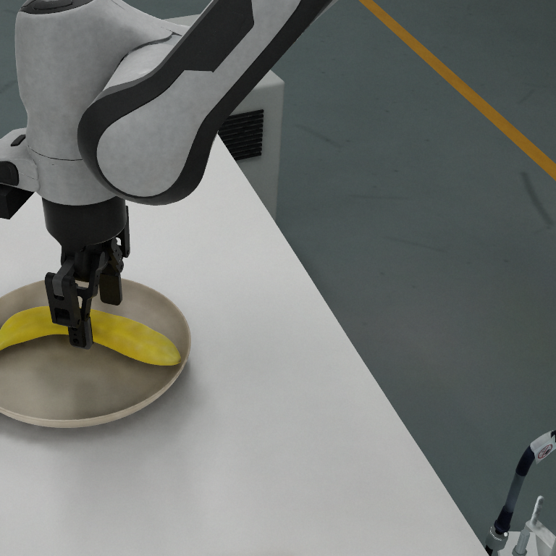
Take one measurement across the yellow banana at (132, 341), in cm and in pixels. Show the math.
True size ≈ 3.5 cm
Edge pixels: (127, 356), (140, 322)
Size in pixels = √((140 − 127)² + (356 − 322)²) = 36 px
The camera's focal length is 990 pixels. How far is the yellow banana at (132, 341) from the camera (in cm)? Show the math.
Distance = focal length × true size / size in pixels = 990 × 3.5 / 36 = 96.2 cm
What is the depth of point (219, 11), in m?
0.681
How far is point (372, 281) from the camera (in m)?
2.488
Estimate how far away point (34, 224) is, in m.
1.187
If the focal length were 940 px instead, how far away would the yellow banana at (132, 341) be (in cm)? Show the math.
Distance = focal length × true size / size in pixels = 940 × 3.5 / 36 = 91.4 cm
